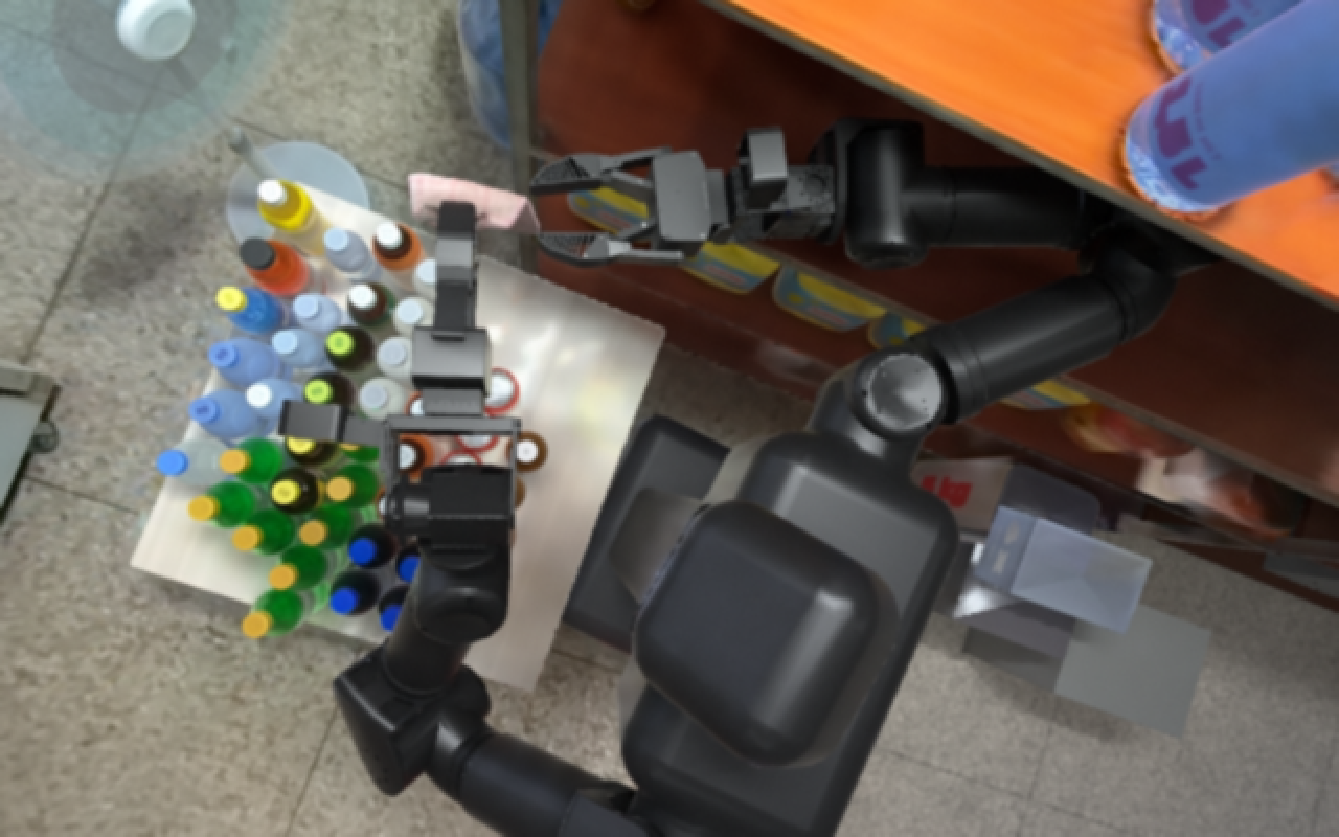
The true width of the translucent rectangular box at <1068, 576> is 14.9cm.
Seen from the camera, the pink cloth lies at a depth of 61.8cm.
